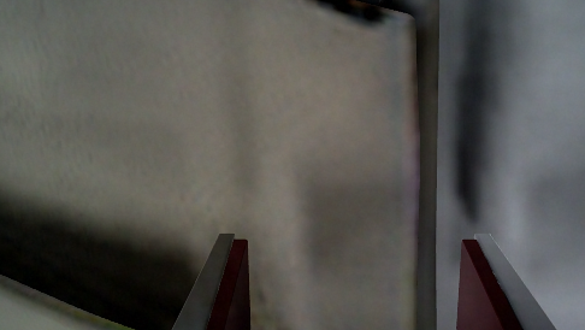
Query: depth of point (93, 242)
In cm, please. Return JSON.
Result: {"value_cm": 21.9}
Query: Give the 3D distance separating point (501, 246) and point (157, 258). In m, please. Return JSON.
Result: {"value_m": 0.097}
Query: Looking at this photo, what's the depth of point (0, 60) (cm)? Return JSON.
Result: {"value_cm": 22.0}
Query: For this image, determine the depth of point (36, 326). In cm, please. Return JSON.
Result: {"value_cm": 19.4}
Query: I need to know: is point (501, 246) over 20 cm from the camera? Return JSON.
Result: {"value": false}
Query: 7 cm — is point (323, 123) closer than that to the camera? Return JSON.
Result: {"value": false}
